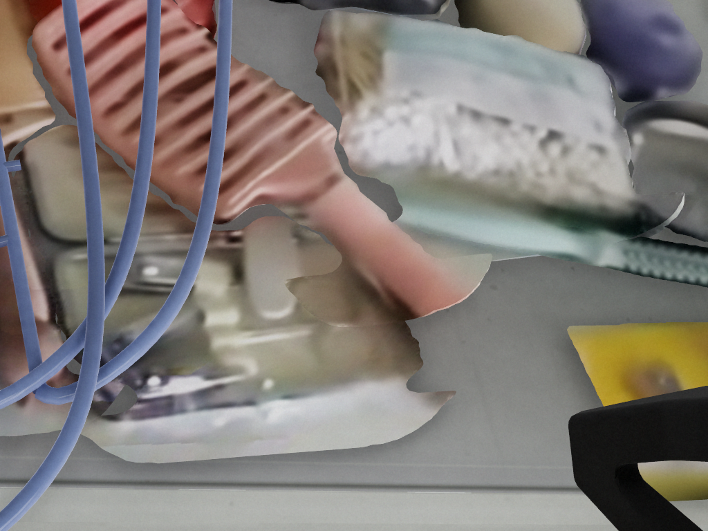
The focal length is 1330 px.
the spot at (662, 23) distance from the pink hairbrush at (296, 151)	228 mm
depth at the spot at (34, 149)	497 mm
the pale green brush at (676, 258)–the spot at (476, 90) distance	107 mm
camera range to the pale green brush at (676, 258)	536 mm
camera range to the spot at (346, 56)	556 mm
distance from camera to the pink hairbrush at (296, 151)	505 mm
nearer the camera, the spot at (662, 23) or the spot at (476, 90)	the spot at (476, 90)
